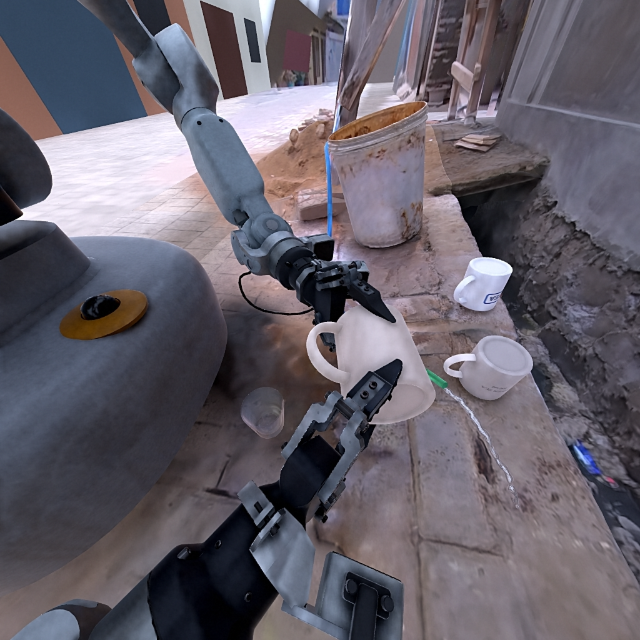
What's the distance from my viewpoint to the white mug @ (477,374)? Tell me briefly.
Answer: About 43.1 cm.
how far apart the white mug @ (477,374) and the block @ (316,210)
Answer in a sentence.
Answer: I get 97.9 cm.
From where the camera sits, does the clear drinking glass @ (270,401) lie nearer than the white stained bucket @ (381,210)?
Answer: yes
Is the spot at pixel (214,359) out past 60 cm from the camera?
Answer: no
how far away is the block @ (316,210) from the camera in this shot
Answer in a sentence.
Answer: I'd say 113.6 cm.
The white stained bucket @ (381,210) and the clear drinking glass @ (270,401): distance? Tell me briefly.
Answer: approx 69.7 cm
